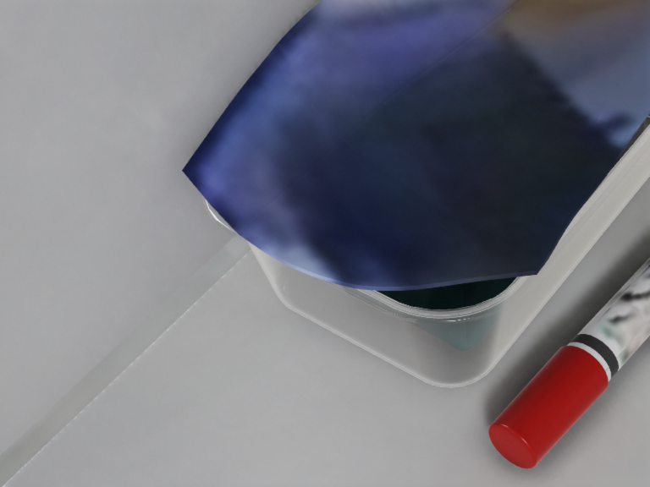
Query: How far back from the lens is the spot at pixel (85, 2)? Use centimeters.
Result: 29.3
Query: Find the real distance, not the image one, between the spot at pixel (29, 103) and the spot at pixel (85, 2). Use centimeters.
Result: 3.1
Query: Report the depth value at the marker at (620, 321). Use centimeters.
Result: 32.4
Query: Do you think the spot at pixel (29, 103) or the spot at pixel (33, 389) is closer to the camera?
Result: spot at pixel (29, 103)
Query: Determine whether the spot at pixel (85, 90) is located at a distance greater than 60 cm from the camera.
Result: Nope.
